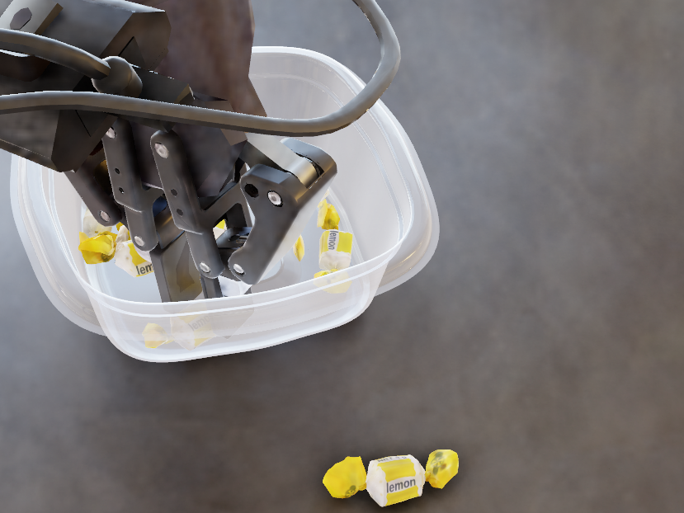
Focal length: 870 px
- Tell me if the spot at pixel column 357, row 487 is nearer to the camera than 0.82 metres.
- Yes
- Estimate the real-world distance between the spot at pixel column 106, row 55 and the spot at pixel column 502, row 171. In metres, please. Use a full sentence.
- The spot at pixel column 106, row 55 and the spot at pixel column 502, row 171 are 0.327 metres apart.
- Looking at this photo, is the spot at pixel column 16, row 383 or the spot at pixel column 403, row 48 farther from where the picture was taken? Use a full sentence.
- Of the pair the spot at pixel column 16, row 383 and the spot at pixel column 403, row 48, the one farther out is the spot at pixel column 403, row 48.
